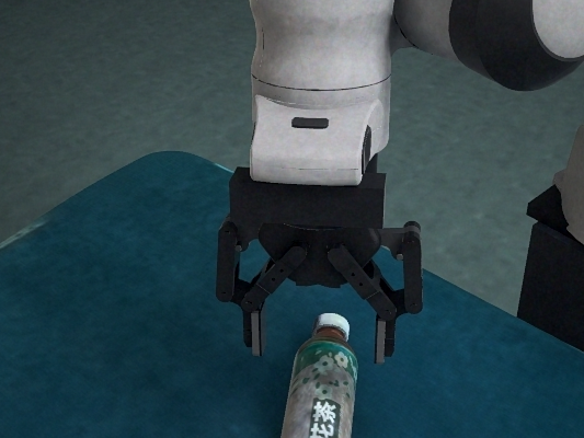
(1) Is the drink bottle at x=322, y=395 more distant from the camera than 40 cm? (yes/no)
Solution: yes
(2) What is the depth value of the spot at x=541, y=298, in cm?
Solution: 94.6 cm
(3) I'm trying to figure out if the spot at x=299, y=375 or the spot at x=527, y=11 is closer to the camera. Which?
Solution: the spot at x=527, y=11
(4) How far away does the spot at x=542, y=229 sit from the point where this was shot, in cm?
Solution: 90.2 cm
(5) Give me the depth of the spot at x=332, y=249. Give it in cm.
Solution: 58.8 cm
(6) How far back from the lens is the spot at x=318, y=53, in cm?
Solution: 51.5 cm
